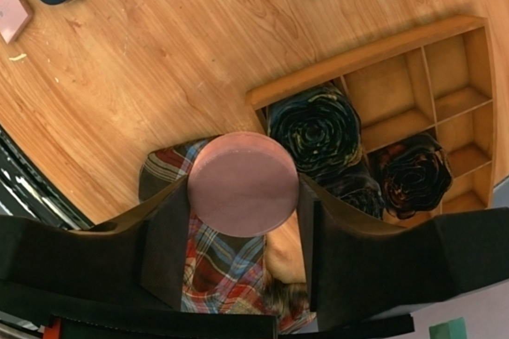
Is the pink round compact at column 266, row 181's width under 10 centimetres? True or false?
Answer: True.
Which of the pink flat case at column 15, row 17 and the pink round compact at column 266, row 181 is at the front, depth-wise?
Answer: The pink round compact.
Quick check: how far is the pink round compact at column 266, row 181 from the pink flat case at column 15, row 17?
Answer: 34.3 centimetres.
